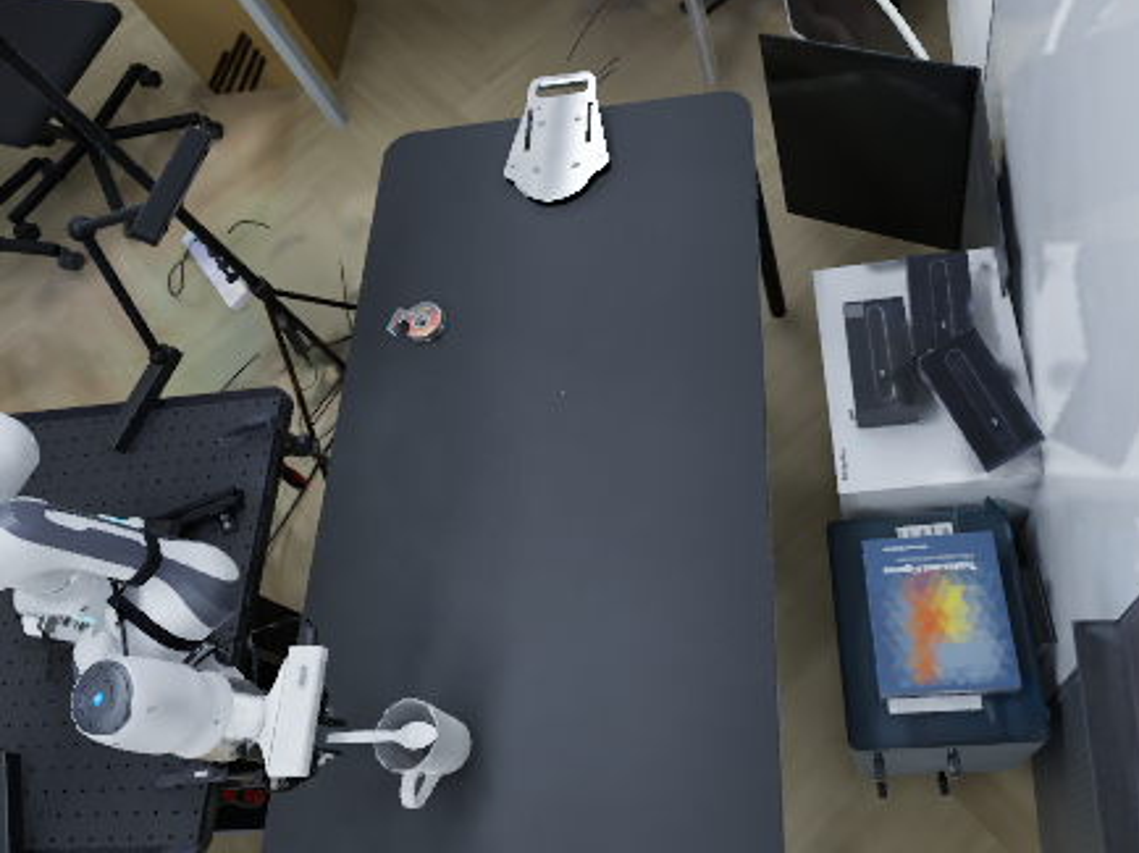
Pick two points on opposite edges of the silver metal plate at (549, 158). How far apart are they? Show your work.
True size: about 16.8 cm
Edge pixels: (511, 148), (603, 133)
Size in the image = sqrt((603 - 511)^2 + (148 - 133)^2) = 93 px
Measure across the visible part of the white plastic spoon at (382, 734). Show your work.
True size: about 13.0 cm
Edge pixels: (333, 734), (434, 734)
Size in the image = 434 - 333 = 101 px
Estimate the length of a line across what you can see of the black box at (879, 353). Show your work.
True size: about 21.2 cm
Edge pixels: (873, 299), (889, 425)
Size in the image = sqrt((889 - 873)^2 + (425 - 299)^2) = 127 px
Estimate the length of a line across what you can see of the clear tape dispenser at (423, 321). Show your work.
True size: about 9.4 cm
Edge pixels: (391, 321), (445, 321)
Size in the image = 445 - 391 = 54 px
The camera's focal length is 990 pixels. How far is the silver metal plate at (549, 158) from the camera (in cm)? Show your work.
Distance from the camera = focal length * true size / size in the image = 990 * 16.8 / 93 = 178.8 cm
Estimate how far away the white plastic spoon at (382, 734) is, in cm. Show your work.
Distance from the camera = focal length * true size / size in the image = 990 * 13.0 / 101 = 127.4 cm
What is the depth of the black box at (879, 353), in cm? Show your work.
Distance from the camera = focal length * true size / size in the image = 990 * 21.2 / 127 = 165.3 cm
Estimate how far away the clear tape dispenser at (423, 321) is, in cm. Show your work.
Distance from the camera = focal length * true size / size in the image = 990 * 9.4 / 54 = 172.3 cm
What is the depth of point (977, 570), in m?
1.525
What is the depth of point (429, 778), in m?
1.275
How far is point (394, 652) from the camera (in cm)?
140.4
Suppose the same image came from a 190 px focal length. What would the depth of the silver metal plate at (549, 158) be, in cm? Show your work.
Distance from the camera = focal length * true size / size in the image = 190 * 16.8 / 93 = 34.3 cm
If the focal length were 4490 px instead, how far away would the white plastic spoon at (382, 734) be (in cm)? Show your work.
Distance from the camera = focal length * true size / size in the image = 4490 * 13.0 / 101 = 577.9 cm
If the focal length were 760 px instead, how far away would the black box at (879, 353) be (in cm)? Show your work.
Distance from the camera = focal length * true size / size in the image = 760 * 21.2 / 127 = 126.9 cm
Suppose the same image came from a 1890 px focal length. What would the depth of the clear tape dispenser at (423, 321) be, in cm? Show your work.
Distance from the camera = focal length * true size / size in the image = 1890 * 9.4 / 54 = 329.0 cm
